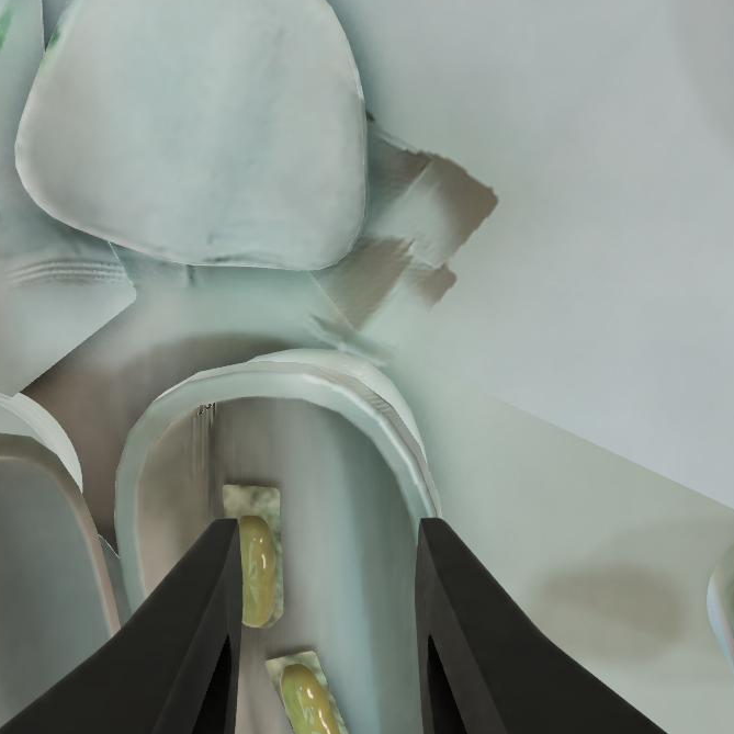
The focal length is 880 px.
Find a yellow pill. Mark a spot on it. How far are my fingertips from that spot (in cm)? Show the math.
Where the fingertips would meet: at (329, 553), depth ≈ 11.7 cm
Yellow pill: at (319, 704), depth ≈ 21.8 cm
Ahead = object depth - fingertip depth = 21.8 - 11.7 = 10.1 cm
Right of the fingertips ≈ -0.3 cm
Down from the fingertips ≈ 5.8 cm
Distance = sqrt(ahead^2 + right^2 + down^2) = sqrt(10.1^2 + (-0.3)^2 + 5.8^2) = 11.7 cm
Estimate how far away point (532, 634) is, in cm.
8.0
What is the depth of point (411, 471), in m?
0.162
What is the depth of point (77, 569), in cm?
17.5
